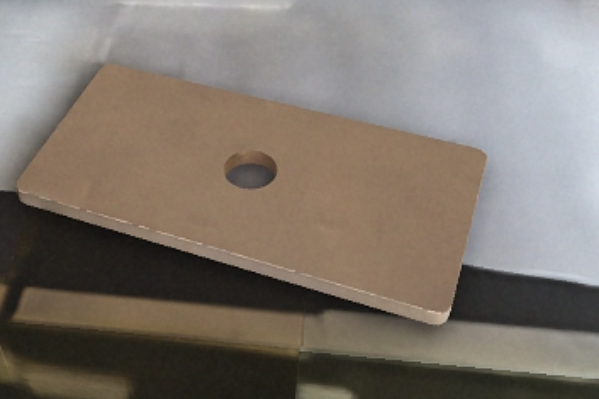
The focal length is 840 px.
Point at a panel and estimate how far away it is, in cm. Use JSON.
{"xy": [377, 235], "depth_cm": 36.7}
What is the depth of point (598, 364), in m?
0.332
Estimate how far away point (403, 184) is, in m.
0.387
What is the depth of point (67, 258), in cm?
38.2
